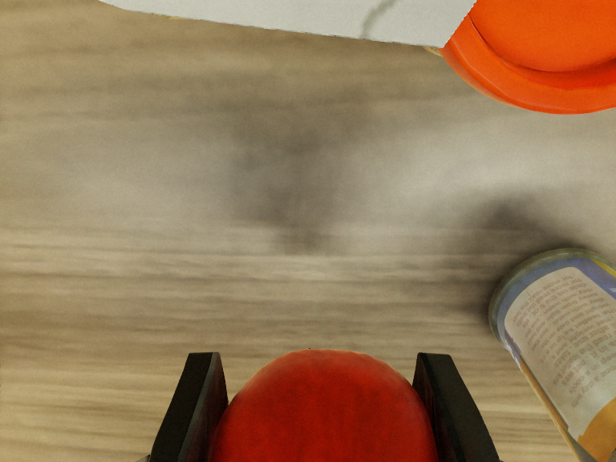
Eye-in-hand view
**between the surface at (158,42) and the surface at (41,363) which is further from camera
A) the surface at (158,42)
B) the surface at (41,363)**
B

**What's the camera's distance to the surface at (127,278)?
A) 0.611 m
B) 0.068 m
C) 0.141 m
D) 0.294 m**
C

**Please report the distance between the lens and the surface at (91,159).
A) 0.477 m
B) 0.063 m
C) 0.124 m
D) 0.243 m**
C

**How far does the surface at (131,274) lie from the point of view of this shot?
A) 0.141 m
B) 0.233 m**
A

